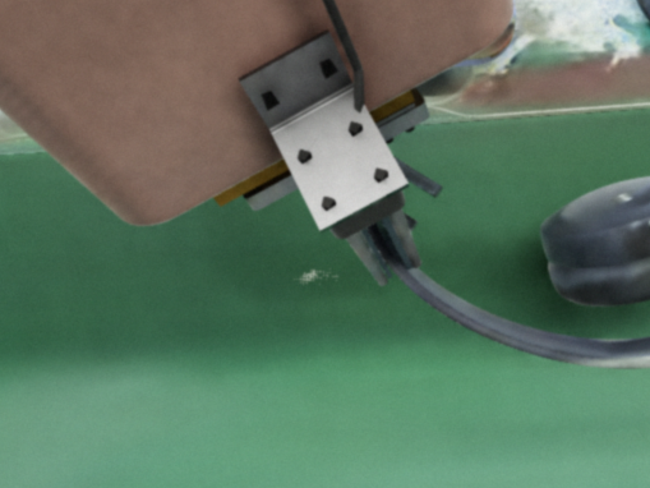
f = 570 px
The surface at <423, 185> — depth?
about 26.4 centimetres
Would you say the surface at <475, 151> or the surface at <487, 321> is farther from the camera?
the surface at <475, 151>
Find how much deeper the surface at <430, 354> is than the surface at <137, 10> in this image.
about 24.7 centimetres
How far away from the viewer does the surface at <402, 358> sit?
about 39.4 centimetres
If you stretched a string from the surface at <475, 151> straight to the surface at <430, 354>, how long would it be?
about 14.9 centimetres
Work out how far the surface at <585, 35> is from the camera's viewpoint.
about 41.1 centimetres
